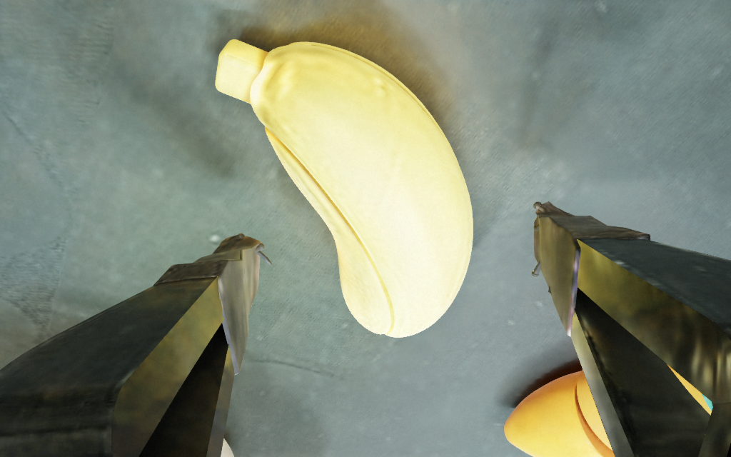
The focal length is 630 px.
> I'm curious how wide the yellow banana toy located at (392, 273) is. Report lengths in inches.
1.2 inches
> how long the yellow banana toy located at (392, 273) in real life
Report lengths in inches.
2.8 inches
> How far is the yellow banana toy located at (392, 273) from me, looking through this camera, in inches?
5.4 inches
